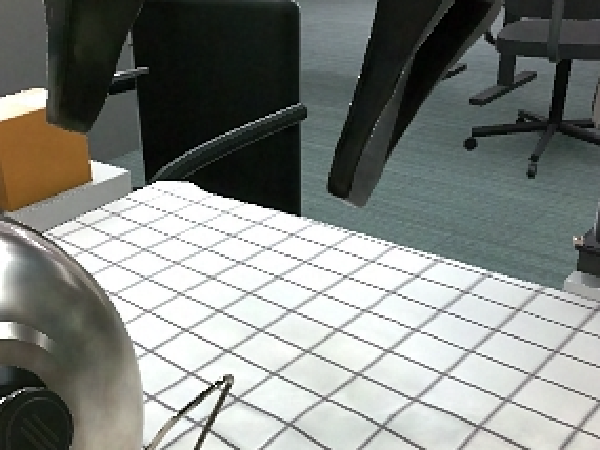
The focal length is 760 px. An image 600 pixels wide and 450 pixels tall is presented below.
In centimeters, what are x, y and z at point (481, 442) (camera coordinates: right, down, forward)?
(11.3, 13.9, 49.2)

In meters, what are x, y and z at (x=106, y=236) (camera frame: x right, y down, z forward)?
(-0.204, 0.012, 0.781)

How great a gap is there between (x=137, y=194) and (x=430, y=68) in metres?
0.696

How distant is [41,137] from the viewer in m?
0.851

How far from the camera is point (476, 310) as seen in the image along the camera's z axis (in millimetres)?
645

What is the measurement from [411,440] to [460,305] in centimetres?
18.3

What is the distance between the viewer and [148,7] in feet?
5.117

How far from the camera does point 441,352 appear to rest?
23.09 inches

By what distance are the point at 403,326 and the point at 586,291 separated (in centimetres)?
16.1

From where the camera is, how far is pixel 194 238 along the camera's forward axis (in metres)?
0.774

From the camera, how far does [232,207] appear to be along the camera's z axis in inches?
33.36

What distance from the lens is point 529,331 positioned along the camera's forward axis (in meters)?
0.616

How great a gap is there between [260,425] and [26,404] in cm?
23.2

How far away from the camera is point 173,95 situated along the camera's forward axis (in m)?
1.602

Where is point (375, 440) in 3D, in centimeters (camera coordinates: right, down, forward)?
(4.8, 14.0, 49.2)

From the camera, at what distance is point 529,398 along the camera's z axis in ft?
1.758
